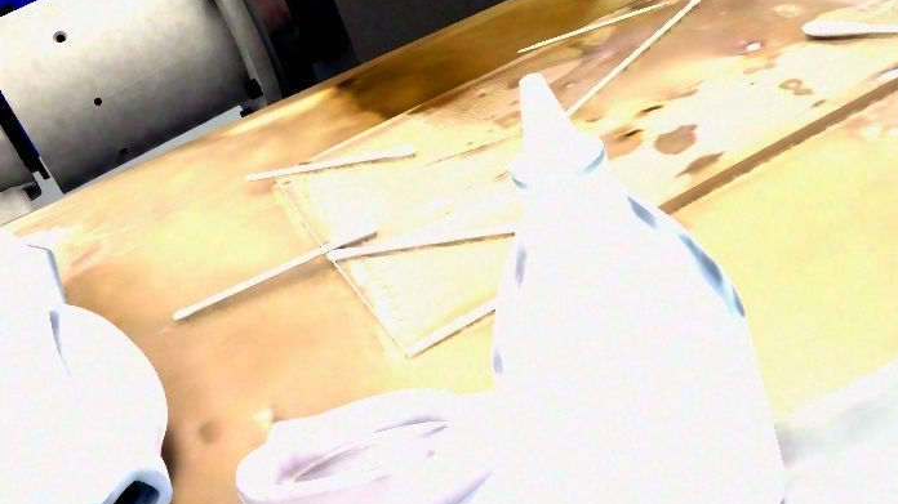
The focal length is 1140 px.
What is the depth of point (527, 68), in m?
0.399
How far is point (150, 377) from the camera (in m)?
0.266
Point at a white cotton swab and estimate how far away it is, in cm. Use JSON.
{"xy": [456, 237], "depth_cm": 31.0}
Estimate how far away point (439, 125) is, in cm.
38.3
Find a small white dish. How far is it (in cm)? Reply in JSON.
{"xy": [401, 437], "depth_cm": 22.7}
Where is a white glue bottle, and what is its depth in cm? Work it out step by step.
Position in the image: (634, 435)
Edge pixels: (509, 425), (752, 342)
Size in the image = √((752 - 509)² + (425 - 342)²) = 257 px
Physical size ≈ 4.1 cm
Distance = focal length × physical size / size in the image = 1140 × 4.1 / 257 = 18.2 cm
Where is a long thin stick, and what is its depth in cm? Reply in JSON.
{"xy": [689, 7], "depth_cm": 39.4}
